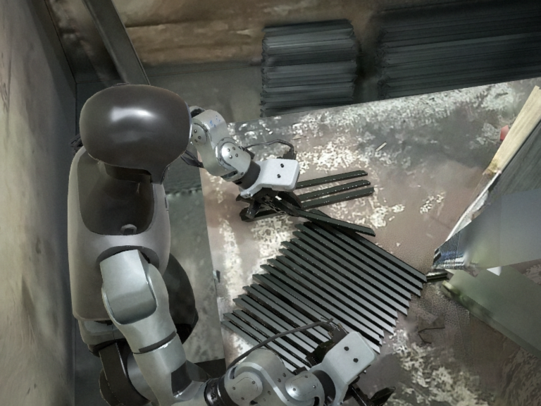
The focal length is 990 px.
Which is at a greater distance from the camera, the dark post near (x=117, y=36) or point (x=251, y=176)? The dark post near (x=117, y=36)
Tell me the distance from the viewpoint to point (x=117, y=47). 2.41 metres
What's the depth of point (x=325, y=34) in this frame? 2.65 metres
